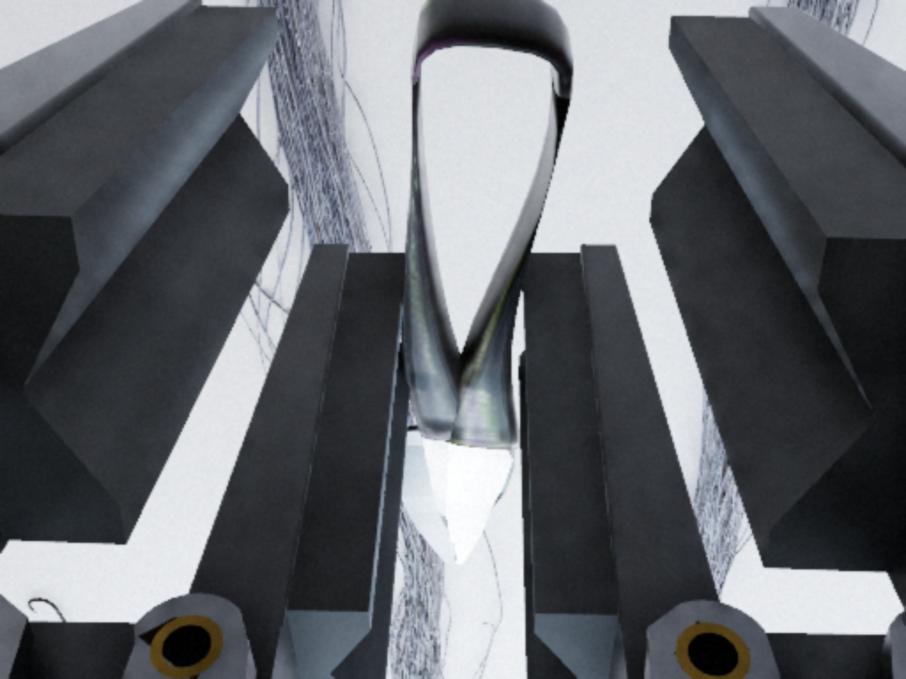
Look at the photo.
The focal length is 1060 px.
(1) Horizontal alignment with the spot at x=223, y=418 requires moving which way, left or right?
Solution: Should be left.
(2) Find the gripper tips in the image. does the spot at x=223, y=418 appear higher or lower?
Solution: In the image, the spot at x=223, y=418 appears lower than the gripper tips.
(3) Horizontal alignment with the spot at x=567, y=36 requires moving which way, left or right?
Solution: Should be right.
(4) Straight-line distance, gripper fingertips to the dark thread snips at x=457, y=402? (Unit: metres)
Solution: The gap is 0.051 metres.
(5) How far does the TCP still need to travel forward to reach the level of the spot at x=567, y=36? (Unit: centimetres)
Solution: Roughly 1.2 centimetres ahead of the tips.
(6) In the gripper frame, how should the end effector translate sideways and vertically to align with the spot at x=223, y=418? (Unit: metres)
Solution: You'd move 0.075 metres to the left and 0.135 metres down.
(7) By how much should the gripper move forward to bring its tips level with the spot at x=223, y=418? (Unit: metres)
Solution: I'd say 0.154 metres.
